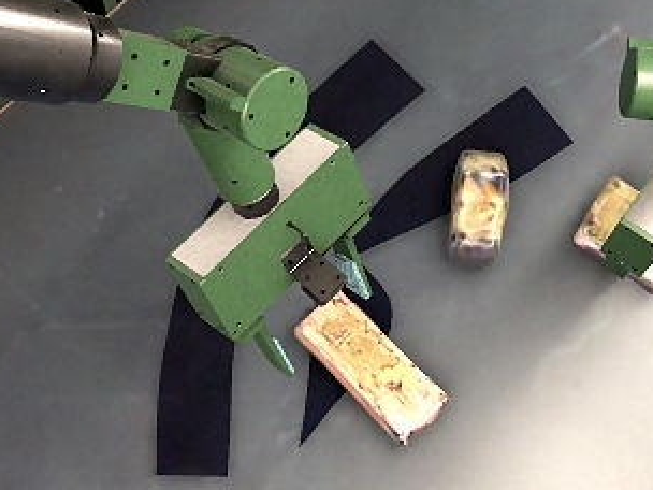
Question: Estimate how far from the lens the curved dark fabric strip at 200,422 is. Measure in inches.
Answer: 44 inches

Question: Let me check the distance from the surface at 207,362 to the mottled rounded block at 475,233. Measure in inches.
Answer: 11 inches

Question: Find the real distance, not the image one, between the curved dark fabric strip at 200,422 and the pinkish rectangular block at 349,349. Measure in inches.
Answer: 6 inches

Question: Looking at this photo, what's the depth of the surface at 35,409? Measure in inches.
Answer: 44 inches

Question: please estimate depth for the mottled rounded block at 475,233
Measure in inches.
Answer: 45 inches

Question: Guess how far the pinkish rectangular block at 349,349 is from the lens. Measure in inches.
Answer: 44 inches

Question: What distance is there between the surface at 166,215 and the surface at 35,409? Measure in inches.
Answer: 9 inches

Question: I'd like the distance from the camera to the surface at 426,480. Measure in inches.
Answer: 44 inches

